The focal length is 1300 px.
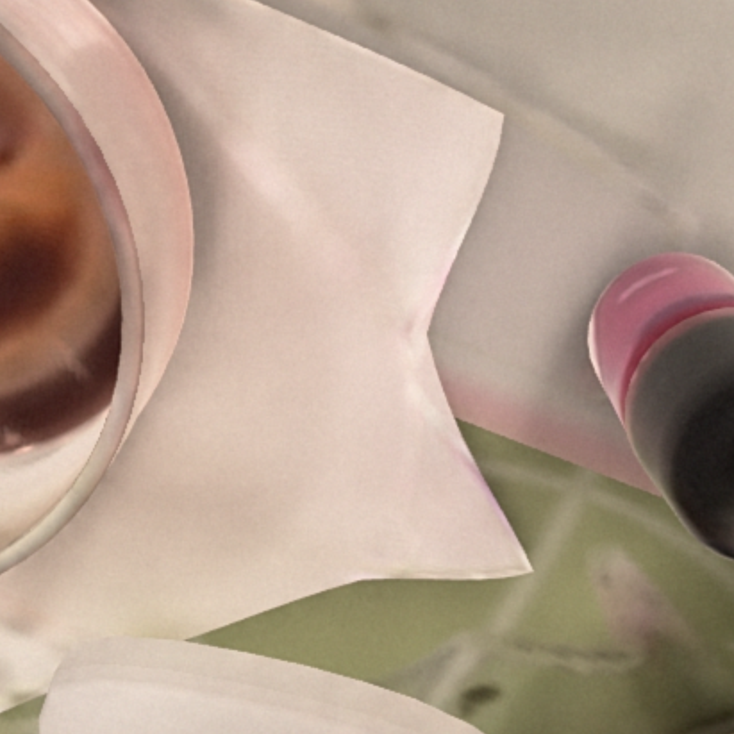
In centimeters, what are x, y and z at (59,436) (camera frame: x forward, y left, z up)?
(15.9, 3.7, -0.9)

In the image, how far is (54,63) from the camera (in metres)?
0.115

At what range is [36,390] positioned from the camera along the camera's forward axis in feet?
0.524

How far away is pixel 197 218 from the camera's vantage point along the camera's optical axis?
0.160 metres

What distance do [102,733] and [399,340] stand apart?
0.331ft

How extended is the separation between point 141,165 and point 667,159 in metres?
0.066

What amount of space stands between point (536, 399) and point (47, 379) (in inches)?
2.40

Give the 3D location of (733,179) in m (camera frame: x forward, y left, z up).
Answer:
(0.158, -0.044, 0.023)

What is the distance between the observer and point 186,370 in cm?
16.5

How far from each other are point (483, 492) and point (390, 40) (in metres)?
0.057

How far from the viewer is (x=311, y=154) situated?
157 mm

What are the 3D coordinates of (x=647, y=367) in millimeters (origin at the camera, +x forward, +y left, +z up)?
(128, -28, 0)

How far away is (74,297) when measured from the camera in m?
0.156

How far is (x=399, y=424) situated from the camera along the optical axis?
0.543ft

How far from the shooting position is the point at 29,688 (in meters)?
0.178

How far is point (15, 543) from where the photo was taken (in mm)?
126
